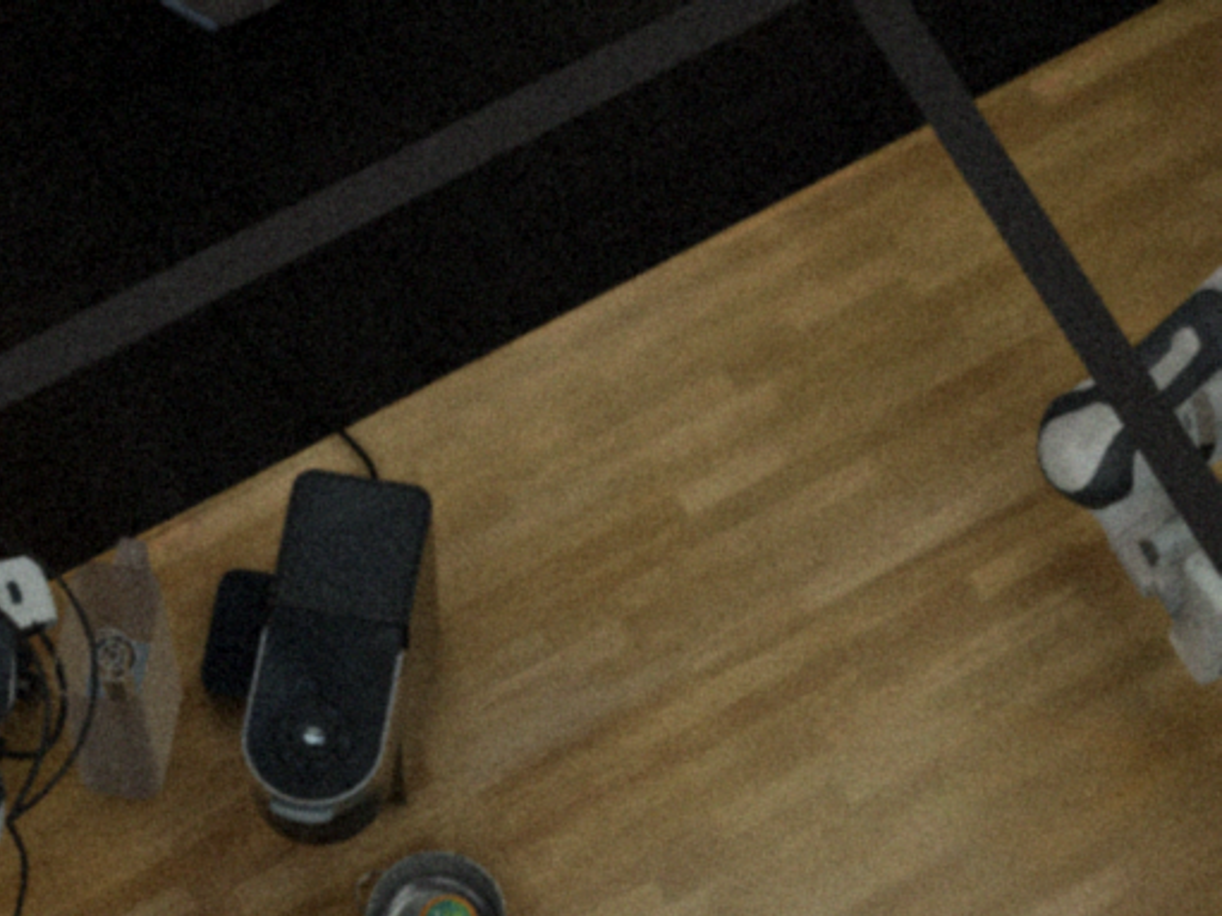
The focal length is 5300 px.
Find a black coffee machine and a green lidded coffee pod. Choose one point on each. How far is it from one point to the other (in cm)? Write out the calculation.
Black coffee machine: pixel (352, 728), depth ≈ 439.0 cm
Green lidded coffee pod: pixel (448, 914), depth ≈ 461.2 cm
Difference across the image ≈ 17.9 cm
Depth difference = 461.2 - 439.0 = 22.2 cm
Distance = √(difference across the image² + depth difference²) = √(17.9² + 22.2²) = 28.5 cm
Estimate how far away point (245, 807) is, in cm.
469.6
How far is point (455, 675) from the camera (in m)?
4.73
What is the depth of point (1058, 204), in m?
4.87
